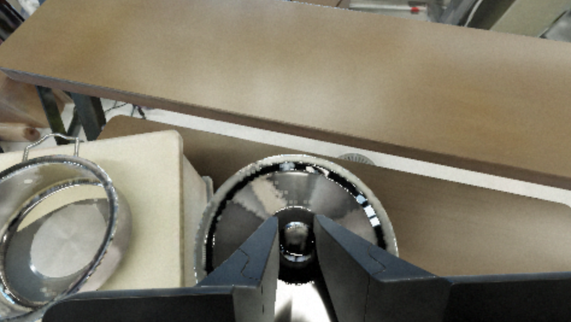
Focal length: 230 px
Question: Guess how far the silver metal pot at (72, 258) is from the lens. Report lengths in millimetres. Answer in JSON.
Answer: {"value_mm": 144}

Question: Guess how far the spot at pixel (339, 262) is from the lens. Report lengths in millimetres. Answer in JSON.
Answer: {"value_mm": 74}

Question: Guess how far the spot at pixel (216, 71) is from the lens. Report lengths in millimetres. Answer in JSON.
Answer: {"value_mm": 201}

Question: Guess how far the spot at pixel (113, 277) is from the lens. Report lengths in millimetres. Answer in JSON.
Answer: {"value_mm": 140}

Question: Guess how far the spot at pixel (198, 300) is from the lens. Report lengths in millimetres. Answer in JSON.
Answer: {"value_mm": 31}

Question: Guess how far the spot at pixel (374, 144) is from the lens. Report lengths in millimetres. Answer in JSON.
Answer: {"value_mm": 179}

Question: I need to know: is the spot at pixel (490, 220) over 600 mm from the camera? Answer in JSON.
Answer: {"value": false}

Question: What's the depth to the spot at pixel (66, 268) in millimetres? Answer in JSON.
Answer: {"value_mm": 141}

